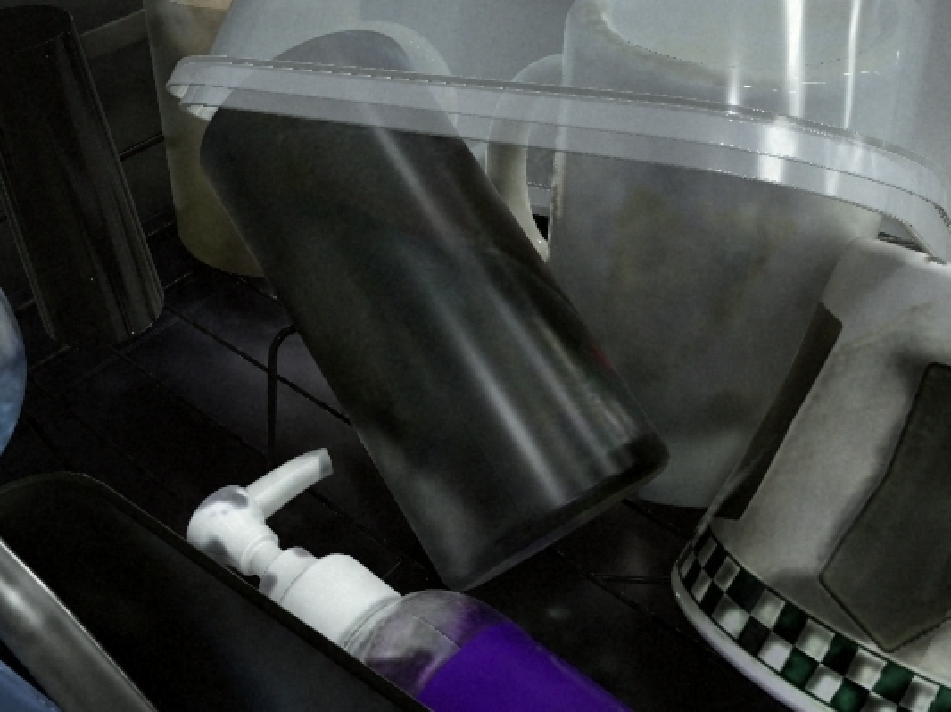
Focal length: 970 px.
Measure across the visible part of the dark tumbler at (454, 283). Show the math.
Physical size ≈ 6.0 cm
Edge pixels: (317, 365), (529, 240)
Size in the image = √((529 − 317)² + (365 − 240)²) = 246 px
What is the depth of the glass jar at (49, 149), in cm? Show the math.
Physical size ≈ 11.2 cm
Edge pixels: (3, 9), (114, 344)
Size in the image = √((114 − 3)² + (344 − 9)²) = 353 px
Depth = focal length × physical size / size in the image = 970 × 11.2 / 353 = 30.8 cm
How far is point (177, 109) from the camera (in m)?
0.329
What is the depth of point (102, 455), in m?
0.343
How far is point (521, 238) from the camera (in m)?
0.238
